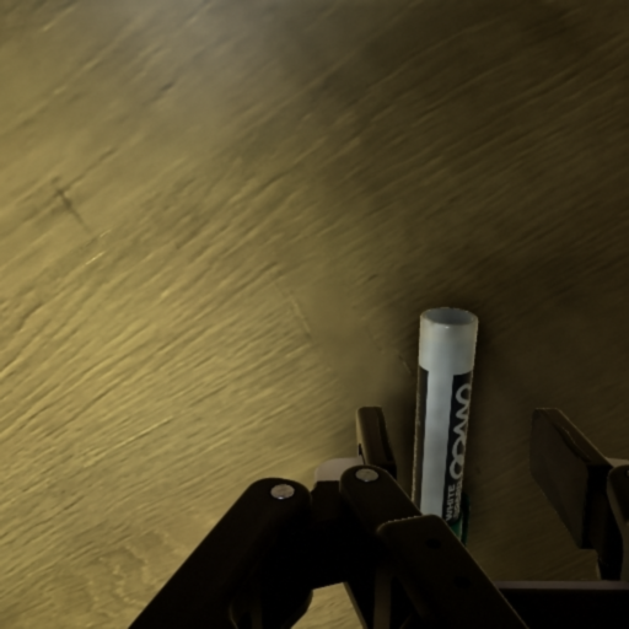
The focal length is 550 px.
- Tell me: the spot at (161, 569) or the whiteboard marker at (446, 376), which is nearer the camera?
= whiteboard marker at (446, 376)
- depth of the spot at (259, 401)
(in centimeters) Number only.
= 19.9
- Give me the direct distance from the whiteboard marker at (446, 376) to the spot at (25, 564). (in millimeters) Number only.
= 192
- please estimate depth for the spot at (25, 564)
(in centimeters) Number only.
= 22.9
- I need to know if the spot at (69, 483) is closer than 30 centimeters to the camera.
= Yep
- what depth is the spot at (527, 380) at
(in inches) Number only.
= 7.6
